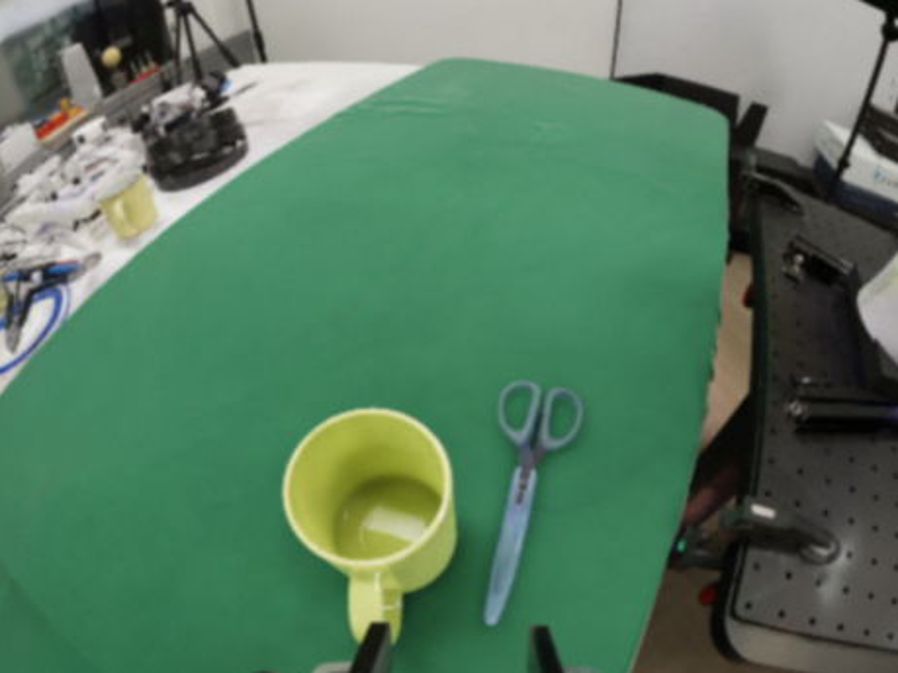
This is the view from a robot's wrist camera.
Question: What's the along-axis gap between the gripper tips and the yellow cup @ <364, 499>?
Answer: Roughly 15.0cm ahead of the tips.

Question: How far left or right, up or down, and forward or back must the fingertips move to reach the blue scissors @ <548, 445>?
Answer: 6.1cm to the right, 5.1cm up and 17.2cm forward in the hand's frame.

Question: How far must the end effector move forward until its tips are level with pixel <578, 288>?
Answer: Pixel <578, 288>: 27.7cm.

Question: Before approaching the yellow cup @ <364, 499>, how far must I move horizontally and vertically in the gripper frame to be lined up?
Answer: Aligning the claw with the yellow cup @ <364, 499> in the gripper's frame takes 6.7cm to the left and 1.5cm up.

